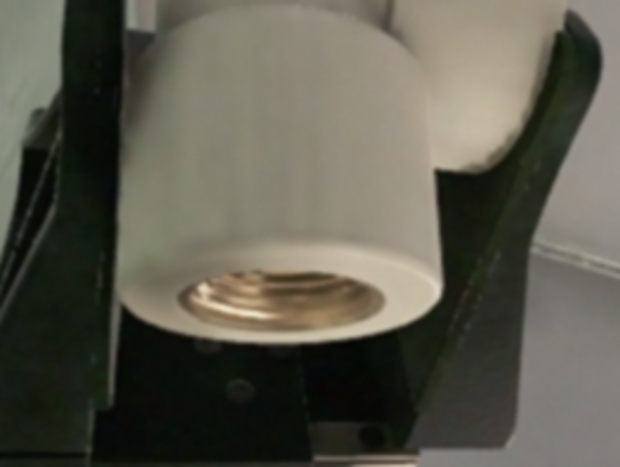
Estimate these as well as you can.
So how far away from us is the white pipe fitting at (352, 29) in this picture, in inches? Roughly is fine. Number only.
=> 3
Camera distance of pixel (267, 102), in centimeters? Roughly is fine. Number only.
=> 7
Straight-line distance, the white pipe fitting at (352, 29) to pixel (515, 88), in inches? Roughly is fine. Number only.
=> 1
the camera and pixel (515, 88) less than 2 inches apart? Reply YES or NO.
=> NO
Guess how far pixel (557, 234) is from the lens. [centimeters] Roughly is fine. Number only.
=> 94
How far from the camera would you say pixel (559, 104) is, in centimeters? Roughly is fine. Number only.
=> 9
